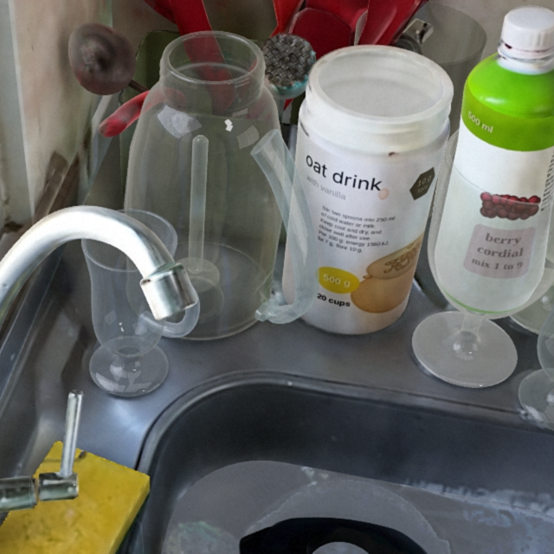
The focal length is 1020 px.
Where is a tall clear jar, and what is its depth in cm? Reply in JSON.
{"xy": [187, 167], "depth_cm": 67.9}
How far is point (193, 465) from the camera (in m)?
0.774
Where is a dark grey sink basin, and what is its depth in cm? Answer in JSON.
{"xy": [508, 444], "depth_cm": 73.4}
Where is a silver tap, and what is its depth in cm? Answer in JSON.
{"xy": [167, 289], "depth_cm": 46.5}
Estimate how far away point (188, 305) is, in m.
0.467
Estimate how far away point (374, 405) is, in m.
0.742
